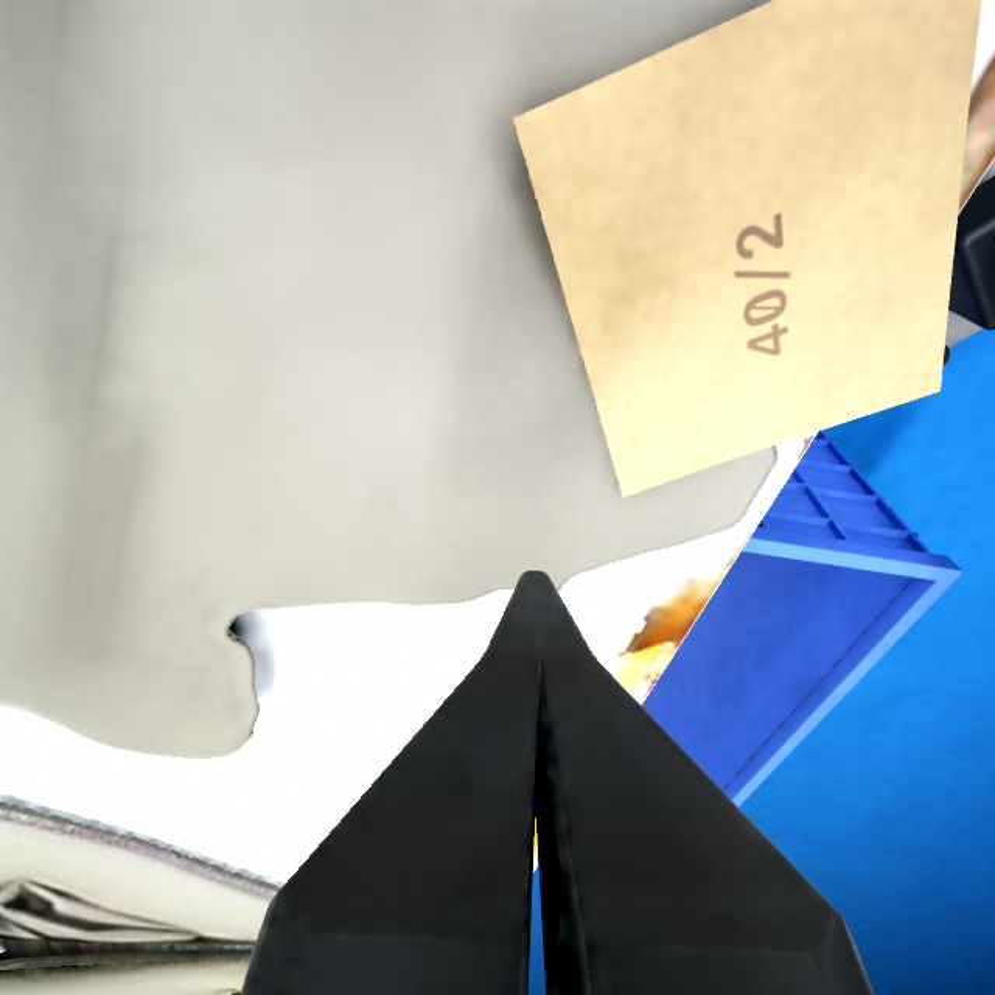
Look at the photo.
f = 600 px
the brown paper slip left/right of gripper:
Right
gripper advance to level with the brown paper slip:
7cm
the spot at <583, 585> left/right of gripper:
Right
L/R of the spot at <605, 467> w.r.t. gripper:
Right
